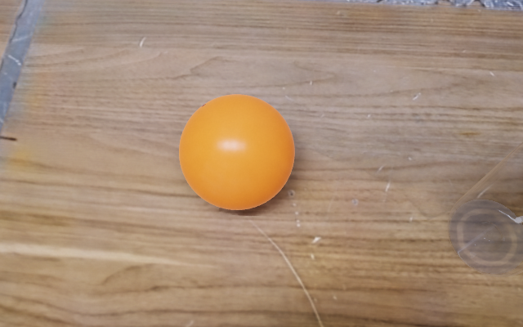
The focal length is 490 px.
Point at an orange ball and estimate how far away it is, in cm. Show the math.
Position in the image: (238, 163)
Edge pixels: (179, 152), (295, 152)
Size in the image = 295 − 179 = 116 px
Real size ≈ 7.2 cm
Distance from the camera = focal length × real size / size in the image = 490 × 7.2 / 116 = 30.4 cm
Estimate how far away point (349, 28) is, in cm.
41.2
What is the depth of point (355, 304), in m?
0.320
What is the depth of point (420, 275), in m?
0.328
